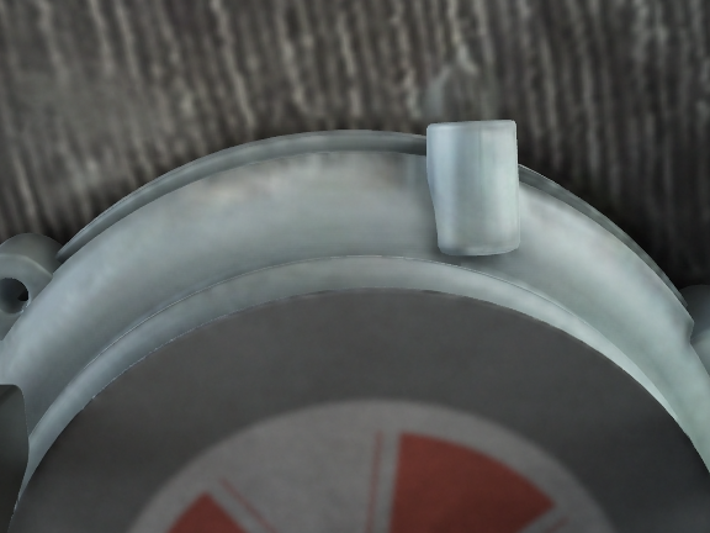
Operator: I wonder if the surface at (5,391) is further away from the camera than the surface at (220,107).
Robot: no
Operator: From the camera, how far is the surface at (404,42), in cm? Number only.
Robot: 14.2
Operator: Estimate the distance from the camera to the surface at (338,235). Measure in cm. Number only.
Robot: 12.8
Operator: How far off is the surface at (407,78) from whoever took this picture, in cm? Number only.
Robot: 14.4
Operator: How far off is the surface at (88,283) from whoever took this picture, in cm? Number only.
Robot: 13.1
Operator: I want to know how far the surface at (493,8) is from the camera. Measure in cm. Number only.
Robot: 14.3
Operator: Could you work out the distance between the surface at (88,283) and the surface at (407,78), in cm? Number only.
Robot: 6.1
